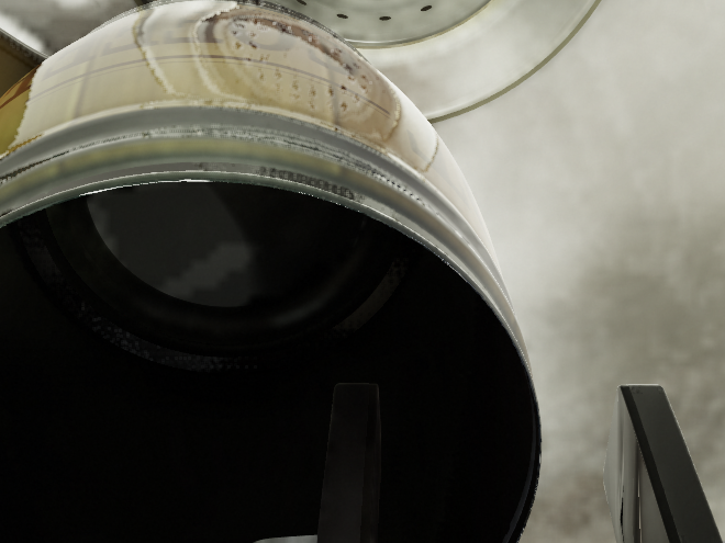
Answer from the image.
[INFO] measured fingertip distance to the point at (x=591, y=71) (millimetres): 102
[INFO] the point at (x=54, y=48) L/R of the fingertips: left
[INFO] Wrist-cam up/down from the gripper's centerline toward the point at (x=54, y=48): up
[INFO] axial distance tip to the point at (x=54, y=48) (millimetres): 76
